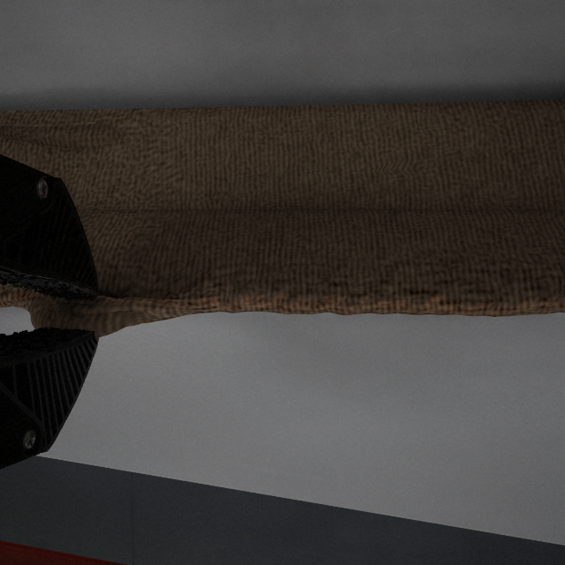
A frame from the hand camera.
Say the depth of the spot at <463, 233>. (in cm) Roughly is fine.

20 centimeters

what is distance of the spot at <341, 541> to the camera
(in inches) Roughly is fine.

66 inches

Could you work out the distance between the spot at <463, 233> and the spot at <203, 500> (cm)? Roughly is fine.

160 centimeters

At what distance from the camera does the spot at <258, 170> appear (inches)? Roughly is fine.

9 inches

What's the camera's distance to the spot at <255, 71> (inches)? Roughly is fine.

9 inches

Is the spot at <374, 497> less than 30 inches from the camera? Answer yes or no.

yes

